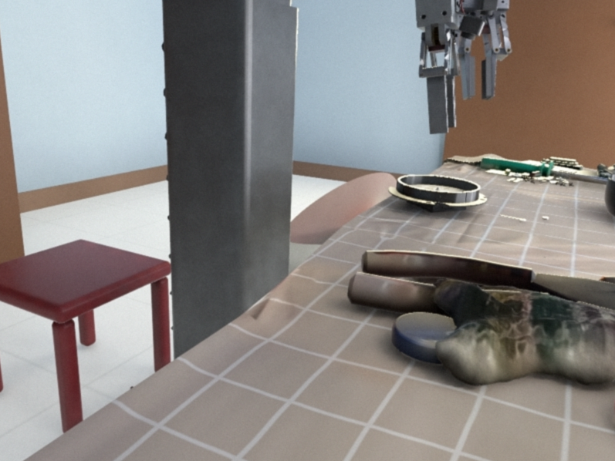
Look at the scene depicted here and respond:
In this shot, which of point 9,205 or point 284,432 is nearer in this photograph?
point 284,432

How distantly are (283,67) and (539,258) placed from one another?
19.29 inches

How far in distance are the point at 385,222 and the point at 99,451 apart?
0.432 meters

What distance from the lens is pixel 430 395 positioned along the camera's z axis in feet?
0.948

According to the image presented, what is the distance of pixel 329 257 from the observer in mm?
488

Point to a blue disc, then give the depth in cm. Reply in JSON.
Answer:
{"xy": [420, 343], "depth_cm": 31.6}

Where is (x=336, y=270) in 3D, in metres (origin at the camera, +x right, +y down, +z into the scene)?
(0.025, 0.035, 0.456)

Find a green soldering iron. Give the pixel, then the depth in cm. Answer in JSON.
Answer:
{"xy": [532, 168], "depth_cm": 92.7}

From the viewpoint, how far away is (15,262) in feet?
3.672

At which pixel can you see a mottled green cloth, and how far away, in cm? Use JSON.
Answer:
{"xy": [523, 324], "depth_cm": 33.4}

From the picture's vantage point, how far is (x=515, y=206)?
0.715 metres

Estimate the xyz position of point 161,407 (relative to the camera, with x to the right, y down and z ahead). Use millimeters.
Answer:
(-74, 89, 264)

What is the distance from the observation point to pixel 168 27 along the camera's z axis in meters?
0.774

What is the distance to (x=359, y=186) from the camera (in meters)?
1.523

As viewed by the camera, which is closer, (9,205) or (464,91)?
(464,91)

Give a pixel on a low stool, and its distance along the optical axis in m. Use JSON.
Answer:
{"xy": [76, 269], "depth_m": 1.097}

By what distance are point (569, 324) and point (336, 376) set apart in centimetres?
15.1

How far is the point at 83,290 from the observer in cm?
99.8

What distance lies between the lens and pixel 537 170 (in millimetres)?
923

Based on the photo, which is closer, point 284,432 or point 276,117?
point 284,432

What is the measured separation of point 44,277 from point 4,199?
3.198 feet
